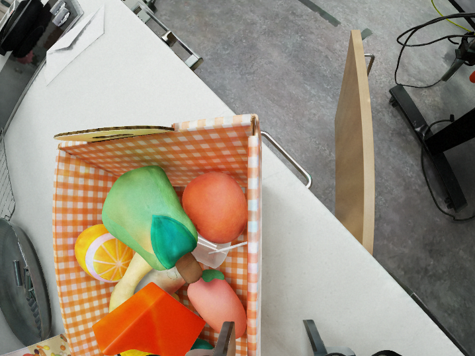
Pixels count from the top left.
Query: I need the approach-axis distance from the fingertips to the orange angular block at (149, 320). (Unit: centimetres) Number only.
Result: 2.3
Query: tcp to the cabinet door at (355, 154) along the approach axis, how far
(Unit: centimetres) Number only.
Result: 33.8
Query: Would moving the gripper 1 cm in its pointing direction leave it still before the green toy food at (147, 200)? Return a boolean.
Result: True
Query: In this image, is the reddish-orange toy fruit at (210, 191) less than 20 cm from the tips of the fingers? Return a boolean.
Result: True
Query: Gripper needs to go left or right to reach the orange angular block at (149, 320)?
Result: left
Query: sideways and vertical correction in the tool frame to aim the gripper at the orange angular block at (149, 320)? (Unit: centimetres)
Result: left by 8.3, down by 1.2
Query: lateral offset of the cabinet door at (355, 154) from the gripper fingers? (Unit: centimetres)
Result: right by 17.7
